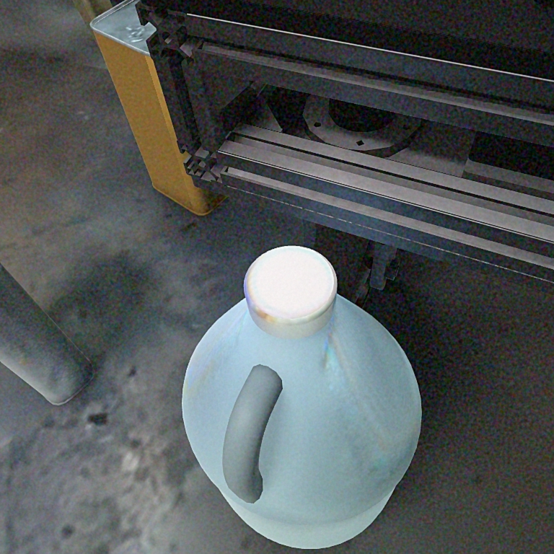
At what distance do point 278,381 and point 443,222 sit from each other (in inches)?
4.88

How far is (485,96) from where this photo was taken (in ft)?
0.694

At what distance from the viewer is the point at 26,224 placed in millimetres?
653

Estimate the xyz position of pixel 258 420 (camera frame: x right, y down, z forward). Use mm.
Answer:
(-8, 65, 224)

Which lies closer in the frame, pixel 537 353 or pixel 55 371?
pixel 55 371

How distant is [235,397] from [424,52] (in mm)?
181

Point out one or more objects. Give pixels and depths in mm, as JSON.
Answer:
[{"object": "grey cylinder", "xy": [50, 348], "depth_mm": 445}, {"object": "translucent plastic jug", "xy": [306, 449], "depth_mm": 251}]

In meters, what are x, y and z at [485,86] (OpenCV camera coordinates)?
(0.084, -0.076, 0.198)

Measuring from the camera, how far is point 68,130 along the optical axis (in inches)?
29.78

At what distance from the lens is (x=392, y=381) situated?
0.272 meters

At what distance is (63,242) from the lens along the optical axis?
0.630m

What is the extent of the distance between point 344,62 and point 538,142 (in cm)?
8.9

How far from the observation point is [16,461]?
477 mm

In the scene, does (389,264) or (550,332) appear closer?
(389,264)

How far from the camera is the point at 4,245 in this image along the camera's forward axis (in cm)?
63.5

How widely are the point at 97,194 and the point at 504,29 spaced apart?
1.931 feet

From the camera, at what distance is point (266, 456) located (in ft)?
0.850

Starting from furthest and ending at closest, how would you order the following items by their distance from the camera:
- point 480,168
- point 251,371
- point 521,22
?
point 480,168 → point 251,371 → point 521,22
